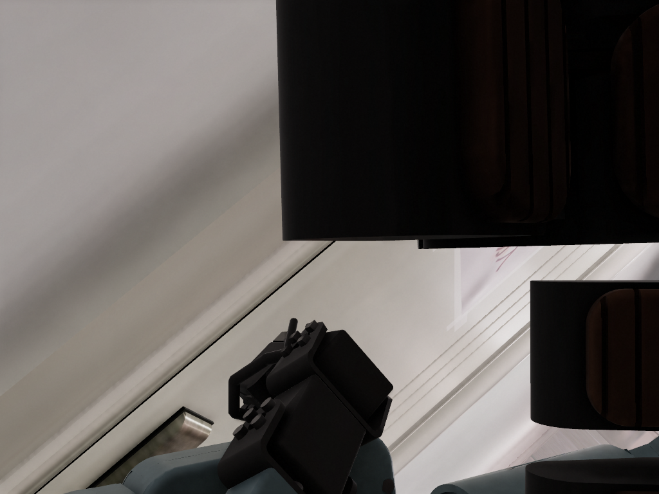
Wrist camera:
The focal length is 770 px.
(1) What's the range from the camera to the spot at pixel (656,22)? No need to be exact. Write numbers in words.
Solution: Six centimetres
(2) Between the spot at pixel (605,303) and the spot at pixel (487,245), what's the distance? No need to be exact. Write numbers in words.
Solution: Four centimetres
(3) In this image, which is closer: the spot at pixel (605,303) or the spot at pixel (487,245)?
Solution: The spot at pixel (487,245)
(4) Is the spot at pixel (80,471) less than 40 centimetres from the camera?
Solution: No
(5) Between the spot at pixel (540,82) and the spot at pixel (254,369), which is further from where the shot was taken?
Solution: The spot at pixel (254,369)
